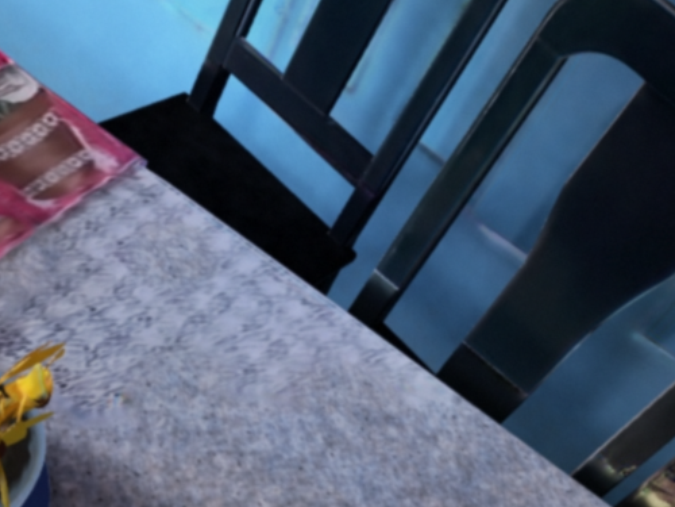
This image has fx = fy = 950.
Prompt: Say the depth of point (529,258).
Response: Close to 918 millimeters.

Prompt: Less than 500 millimeters between the lens and point (663,242)?
Response: No.

Prompt: In terms of depth, which comes first from the camera: point (411,279) or point (590,41)?
Response: Pretty sure it's point (590,41).

Prompt: whether point (35,396) is farther from the viewer than point (672,7)
Response: No.

Prompt: What depth would a depth sensor at the camera report for point (531,41)?
Response: It's roughly 837 millimeters from the lens.

